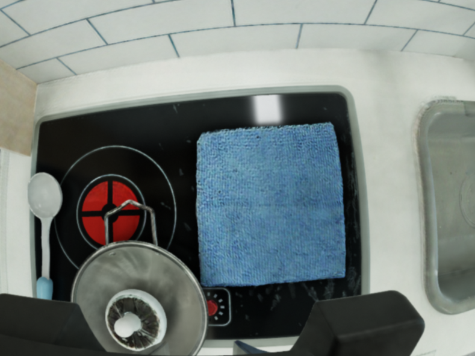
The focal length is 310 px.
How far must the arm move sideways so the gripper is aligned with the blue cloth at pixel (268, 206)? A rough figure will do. 2in right
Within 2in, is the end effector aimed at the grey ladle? no
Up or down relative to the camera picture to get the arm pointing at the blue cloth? up
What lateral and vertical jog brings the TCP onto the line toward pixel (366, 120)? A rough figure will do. 5in right; 4in up
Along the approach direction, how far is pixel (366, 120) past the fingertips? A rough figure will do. about 4in
